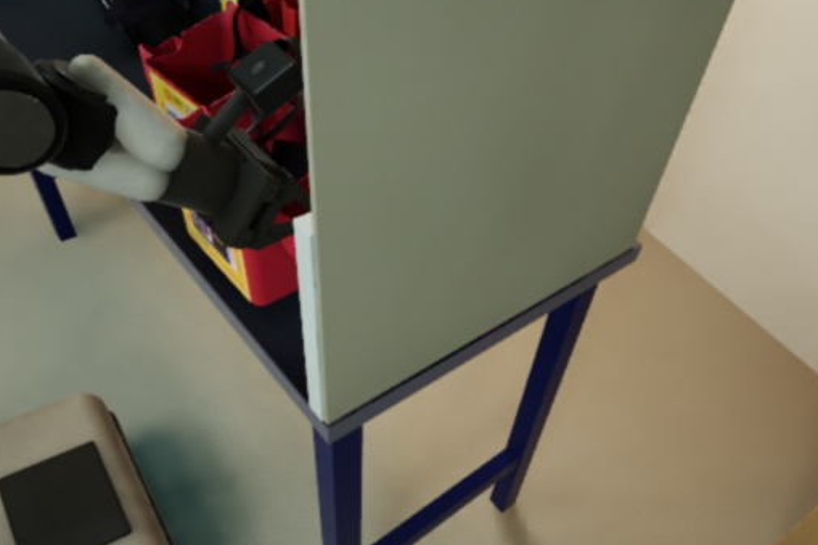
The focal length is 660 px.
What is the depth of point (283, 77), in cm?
47.5
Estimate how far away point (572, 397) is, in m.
1.630
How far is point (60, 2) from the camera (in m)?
1.073
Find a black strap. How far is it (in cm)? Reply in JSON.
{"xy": [153, 18], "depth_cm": 100.9}
